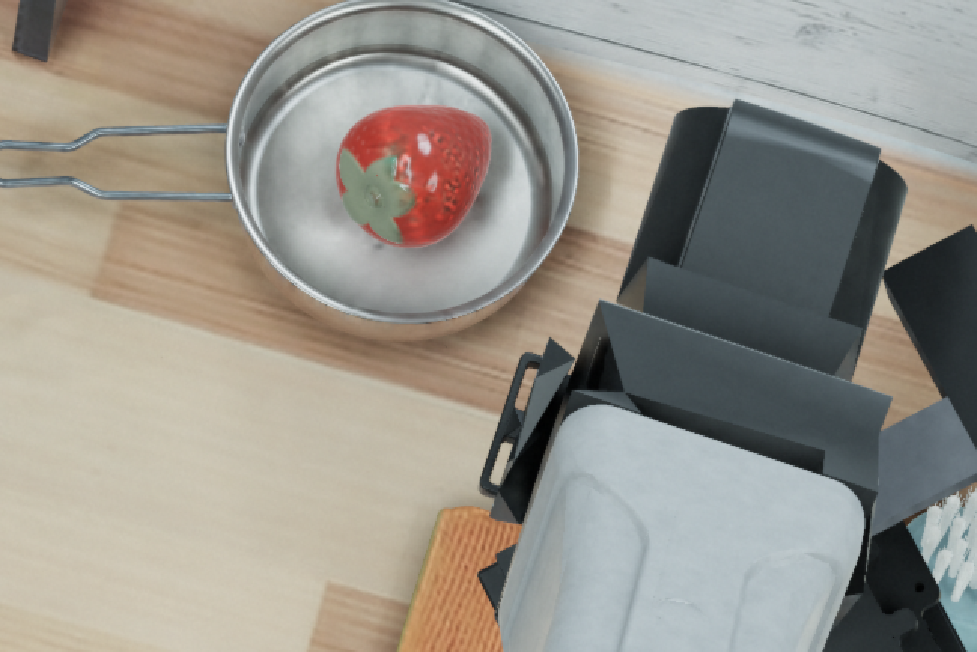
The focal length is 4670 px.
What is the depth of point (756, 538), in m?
0.924
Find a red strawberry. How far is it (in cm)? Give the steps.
Position in the image: (428, 196)
Endpoints: (336, 176), (484, 176)
Span in pixels = 484 - 336 = 148 px
True span: about 4.1 cm
Distance = focal length * true span / span in pixels = 4670 * 4.1 / 148 = 129.4 cm
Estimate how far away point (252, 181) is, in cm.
130.5
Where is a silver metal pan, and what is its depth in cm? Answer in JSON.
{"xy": [289, 205], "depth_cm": 130.4}
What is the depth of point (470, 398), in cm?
129.0
